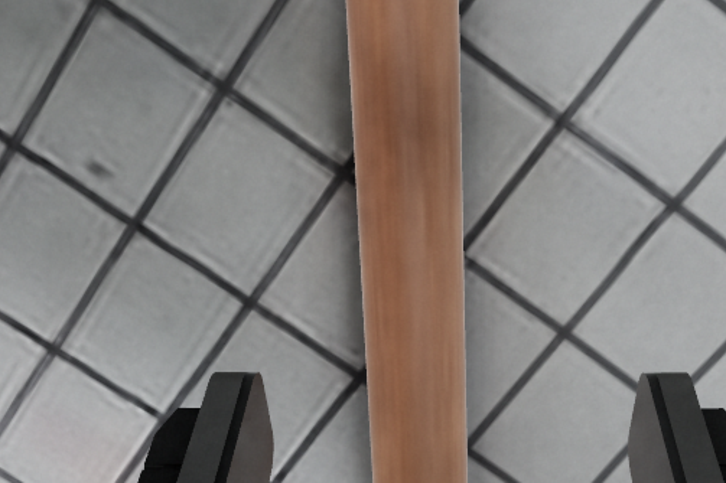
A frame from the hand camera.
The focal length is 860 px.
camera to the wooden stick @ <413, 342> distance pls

21.7 cm

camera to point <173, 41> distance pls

22.3 cm

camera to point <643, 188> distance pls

23.1 cm

